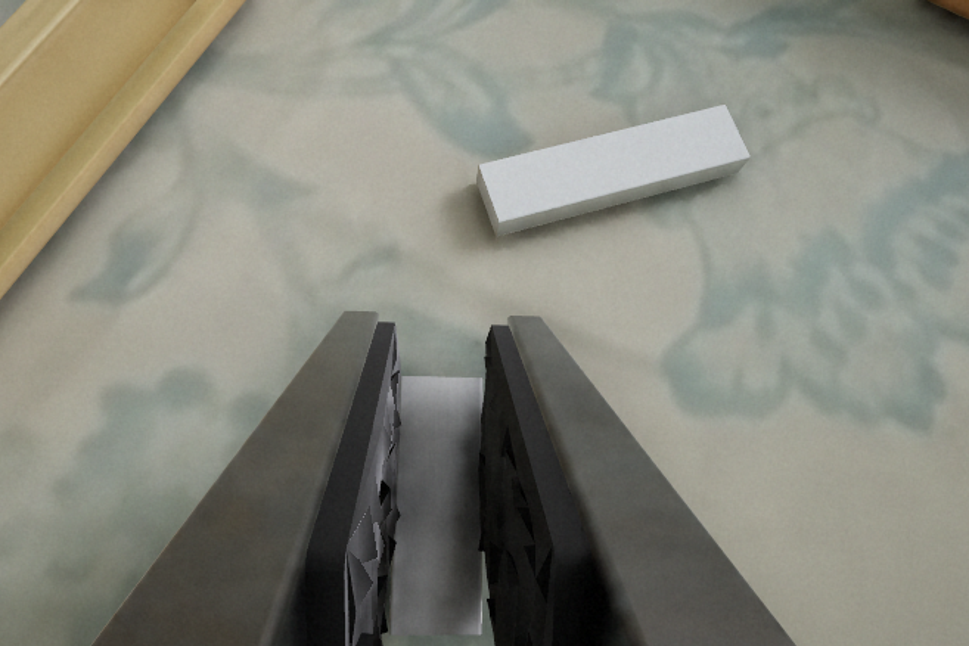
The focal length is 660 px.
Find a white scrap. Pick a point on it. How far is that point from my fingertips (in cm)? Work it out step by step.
Where the fingertips would meet: pixel (440, 418), depth ≈ 7.8 cm
White scrap: pixel (621, 160), depth ≈ 10.3 cm
Forward = object depth − fingertip depth = 10.3 − 7.8 = 2.5 cm
Right of the fingertips ≈ 2.7 cm
Down from the fingertips ≈ -3.8 cm
Distance = √(forward² + right² + down²) = √(2.5² + 2.7² + (-3.8)²) = 5.3 cm
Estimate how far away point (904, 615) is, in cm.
9.2
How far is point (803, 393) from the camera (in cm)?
10.0
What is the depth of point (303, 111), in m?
0.107
